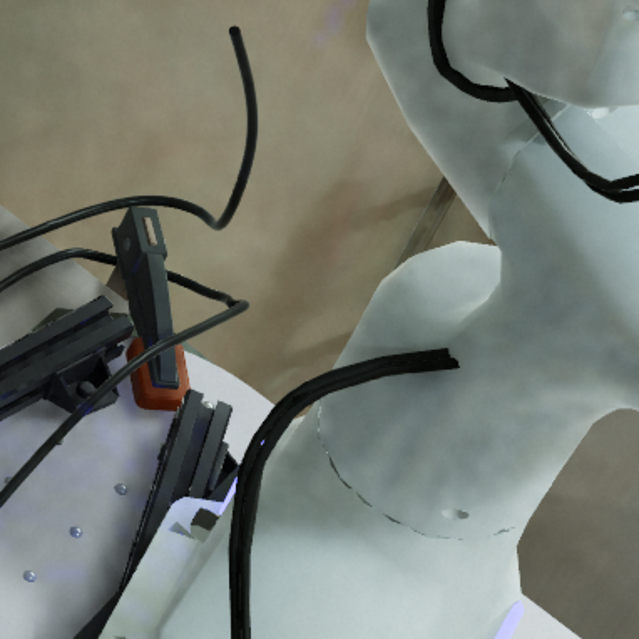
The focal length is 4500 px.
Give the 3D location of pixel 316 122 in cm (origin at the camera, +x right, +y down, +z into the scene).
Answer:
(-0.1, -11.6, 264.9)

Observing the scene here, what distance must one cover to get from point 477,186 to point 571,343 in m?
0.078

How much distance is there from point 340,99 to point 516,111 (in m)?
0.788

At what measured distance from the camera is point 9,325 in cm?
223.4

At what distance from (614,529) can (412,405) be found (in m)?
0.699

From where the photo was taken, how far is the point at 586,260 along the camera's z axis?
5.997ft

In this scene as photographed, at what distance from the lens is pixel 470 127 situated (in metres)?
1.858

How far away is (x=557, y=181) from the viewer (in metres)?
1.836

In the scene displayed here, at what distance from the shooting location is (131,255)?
2.254 metres

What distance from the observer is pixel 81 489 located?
2.169 m

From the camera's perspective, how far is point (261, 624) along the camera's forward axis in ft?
6.544

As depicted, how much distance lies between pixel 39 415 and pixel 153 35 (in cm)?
56.6

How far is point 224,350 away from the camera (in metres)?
2.780

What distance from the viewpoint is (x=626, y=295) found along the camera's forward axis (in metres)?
1.818

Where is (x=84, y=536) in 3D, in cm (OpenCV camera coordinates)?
(-11.2, 10.4, 215.0)

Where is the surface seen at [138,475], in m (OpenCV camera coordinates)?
(-0.088, 0.076, 2.188)
